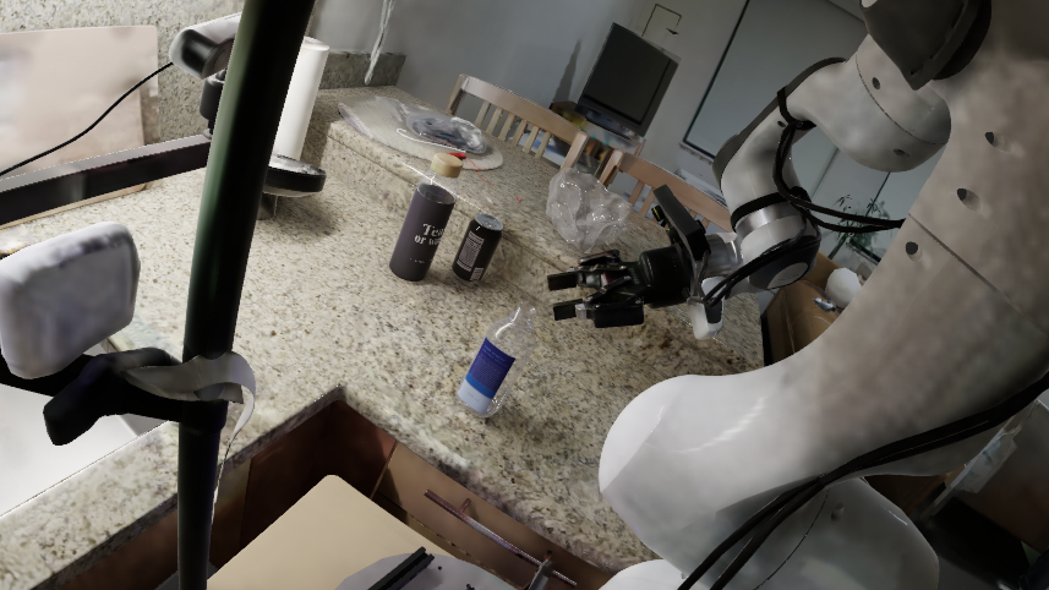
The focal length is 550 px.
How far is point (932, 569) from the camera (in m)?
0.19
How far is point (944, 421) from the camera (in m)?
0.16
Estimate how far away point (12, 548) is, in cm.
33.1
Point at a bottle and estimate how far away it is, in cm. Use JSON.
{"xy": [432, 225], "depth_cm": 91.8}
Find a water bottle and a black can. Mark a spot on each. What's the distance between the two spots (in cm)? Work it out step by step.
Water bottle: at (511, 337), depth ≈ 67.9 cm
Black can: at (476, 253), depth ≈ 100.1 cm
Difference in the image plane ≈ 9.6 cm
Depth difference = 100.1 - 67.9 = 32.2 cm
Total distance = sqrt(difference in the image plane^2 + depth difference^2) = sqrt(9.6^2 + 32.2^2) = 33.6 cm
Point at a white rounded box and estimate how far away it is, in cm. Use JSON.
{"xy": [43, 305], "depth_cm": 22.0}
